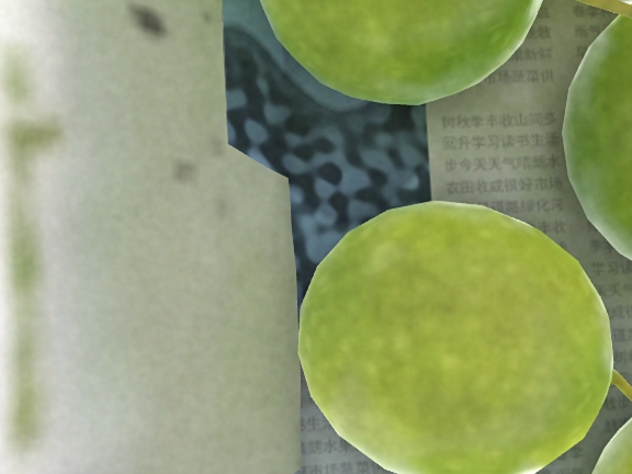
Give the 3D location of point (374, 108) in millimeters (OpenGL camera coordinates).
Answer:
(14, 30, -158)

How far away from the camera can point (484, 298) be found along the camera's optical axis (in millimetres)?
106

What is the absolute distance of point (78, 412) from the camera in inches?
4.31

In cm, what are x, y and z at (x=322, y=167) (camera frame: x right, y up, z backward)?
(0.1, 1.6, -15.7)

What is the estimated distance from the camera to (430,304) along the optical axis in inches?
4.19

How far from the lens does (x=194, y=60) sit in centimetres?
13.7

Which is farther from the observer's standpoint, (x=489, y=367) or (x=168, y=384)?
(x=168, y=384)

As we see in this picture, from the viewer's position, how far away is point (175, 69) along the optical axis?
0.133 metres

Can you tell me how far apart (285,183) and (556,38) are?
0.242 ft

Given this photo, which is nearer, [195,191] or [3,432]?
[3,432]

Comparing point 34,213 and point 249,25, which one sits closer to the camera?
point 34,213

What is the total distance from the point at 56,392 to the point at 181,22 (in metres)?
0.073

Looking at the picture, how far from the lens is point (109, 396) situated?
114 millimetres

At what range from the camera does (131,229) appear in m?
0.120

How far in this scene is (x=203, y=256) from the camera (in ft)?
0.436

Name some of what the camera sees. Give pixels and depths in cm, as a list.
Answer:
- green fruit (412,304): 10.8 cm
